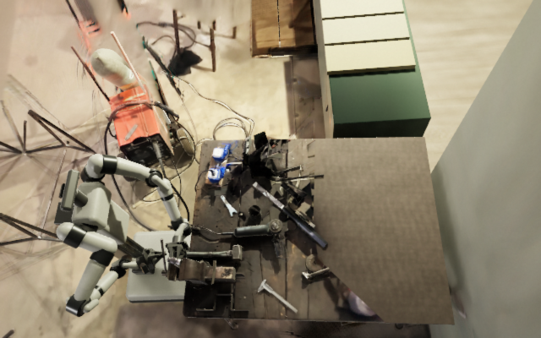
Find which of the twin power socket @ (215, 180) and the bench vise @ (193, 273) lies farther from the camera. Reply in plain English.
The more distant is the twin power socket.
what depth is the silver caliper @ (282, 301) at
Reply in plain English.
Depth: 202 centimeters.
How far is the hammer @ (234, 252) from me, looking through this camera? Reply in plain English.
The depth is 211 centimeters.
Need depth of the spot at pixel (126, 132) from the camera. Reply in plain English.
About 280 centimeters from the camera.
how far is it the silver caliper @ (282, 301) to the hammer @ (234, 252)
Reply in plain English.
Roughly 34 centimeters.
Would the spot at pixel (252, 248) be farther from the viewpoint than the spot at pixel (405, 42)? True or false?
False.
